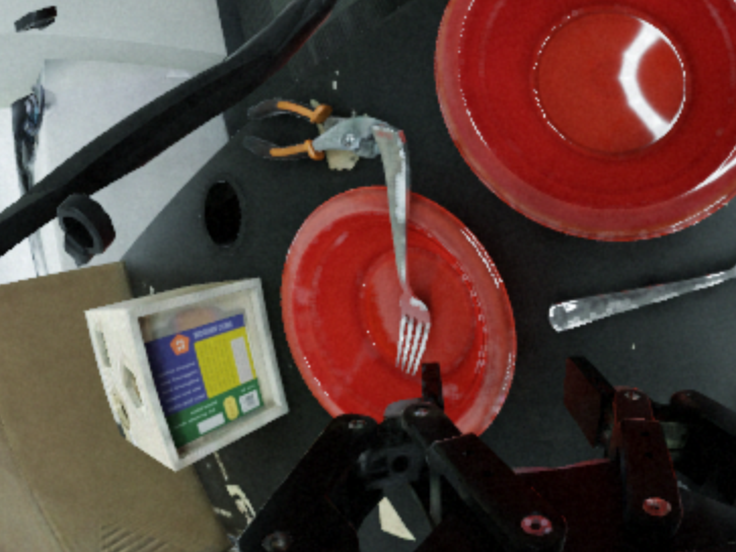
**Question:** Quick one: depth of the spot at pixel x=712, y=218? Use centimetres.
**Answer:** Roughly 17.4 cm.

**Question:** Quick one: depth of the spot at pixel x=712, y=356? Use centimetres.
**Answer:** Roughly 18.2 cm.

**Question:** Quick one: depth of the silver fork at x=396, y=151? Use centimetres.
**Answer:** Roughly 20.2 cm.

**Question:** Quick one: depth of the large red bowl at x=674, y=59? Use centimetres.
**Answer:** Roughly 16.8 cm.

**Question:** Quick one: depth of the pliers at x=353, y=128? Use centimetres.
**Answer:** Roughly 29.3 cm.

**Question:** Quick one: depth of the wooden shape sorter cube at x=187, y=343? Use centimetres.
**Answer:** Roughly 34.0 cm.

